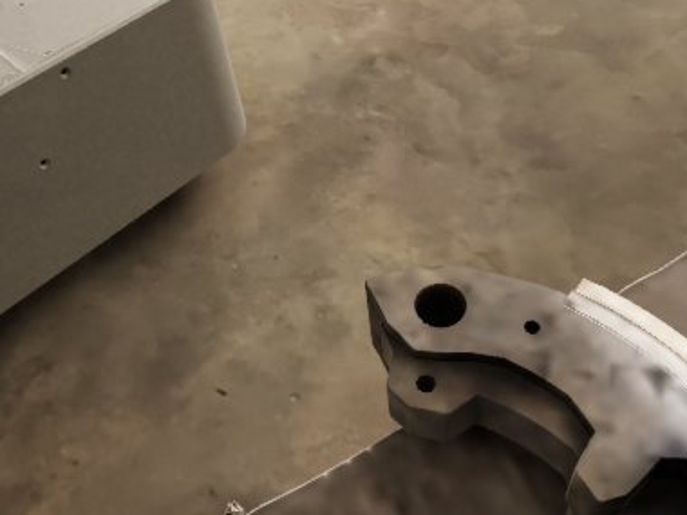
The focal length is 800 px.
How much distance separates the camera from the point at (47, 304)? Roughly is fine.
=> roughly 0.77 m
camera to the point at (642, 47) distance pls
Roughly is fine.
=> roughly 0.92 m
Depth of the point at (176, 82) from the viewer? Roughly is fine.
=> roughly 0.70 m
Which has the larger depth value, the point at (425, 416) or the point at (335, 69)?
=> the point at (335, 69)
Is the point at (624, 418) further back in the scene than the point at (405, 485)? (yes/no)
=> no
